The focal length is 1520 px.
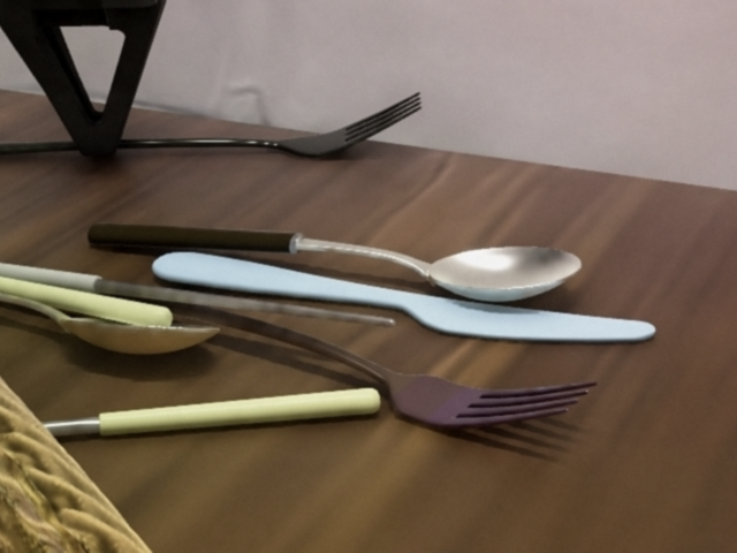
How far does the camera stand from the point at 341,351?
17.87 inches

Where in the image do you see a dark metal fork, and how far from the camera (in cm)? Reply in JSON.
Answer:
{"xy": [359, 129], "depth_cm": 64.6}

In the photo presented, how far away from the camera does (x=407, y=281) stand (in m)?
0.523

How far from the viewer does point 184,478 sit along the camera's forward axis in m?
0.407

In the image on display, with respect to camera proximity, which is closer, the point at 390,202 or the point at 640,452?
the point at 640,452

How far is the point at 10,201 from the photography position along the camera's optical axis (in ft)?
1.963

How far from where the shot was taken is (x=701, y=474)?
0.406 meters

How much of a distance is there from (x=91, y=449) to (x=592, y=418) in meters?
0.142

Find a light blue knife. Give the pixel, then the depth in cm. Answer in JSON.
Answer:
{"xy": [580, 328], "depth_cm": 48.1}

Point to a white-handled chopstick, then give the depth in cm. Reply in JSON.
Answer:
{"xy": [1, 271], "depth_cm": 51.3}

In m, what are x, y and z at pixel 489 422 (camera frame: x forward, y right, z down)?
(0.417, 0.033, 0.040)

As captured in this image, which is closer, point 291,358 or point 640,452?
point 640,452

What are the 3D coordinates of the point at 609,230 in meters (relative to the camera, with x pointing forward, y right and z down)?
(0.562, 0.089, -0.017)

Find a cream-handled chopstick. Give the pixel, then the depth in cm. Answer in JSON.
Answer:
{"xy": [82, 426], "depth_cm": 42.4}

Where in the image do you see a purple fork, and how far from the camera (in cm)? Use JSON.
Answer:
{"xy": [445, 408], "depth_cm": 43.4}

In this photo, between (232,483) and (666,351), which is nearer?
(232,483)

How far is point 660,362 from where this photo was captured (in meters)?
0.465

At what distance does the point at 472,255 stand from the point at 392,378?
91 millimetres

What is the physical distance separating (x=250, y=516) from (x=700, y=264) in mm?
216

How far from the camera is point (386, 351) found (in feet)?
1.555

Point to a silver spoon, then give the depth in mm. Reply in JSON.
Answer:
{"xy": [470, 267], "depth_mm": 520}

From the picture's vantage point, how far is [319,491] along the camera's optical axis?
40.0 centimetres

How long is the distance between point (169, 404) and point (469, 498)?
0.100 meters
